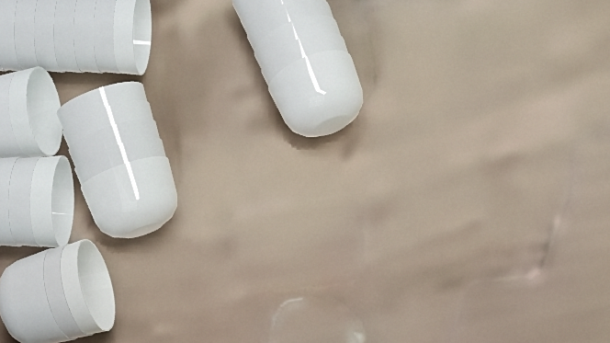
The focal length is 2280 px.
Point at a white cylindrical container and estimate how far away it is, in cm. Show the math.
Pixel: (328, 104)
Opposite edges: (281, 114), (357, 75)
Span in the image = sqrt((357 - 281)**2 + (114 - 75)**2) = 85 px
Actual span ~ 4.2 cm
Depth = focal length * actual span / span in the image = 2280 * 4.2 / 85 = 112.7 cm
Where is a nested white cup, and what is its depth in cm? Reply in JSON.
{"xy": [69, 3], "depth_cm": 115.3}
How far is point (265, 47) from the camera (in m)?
1.135
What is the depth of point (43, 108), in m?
1.175
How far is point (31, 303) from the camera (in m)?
1.091
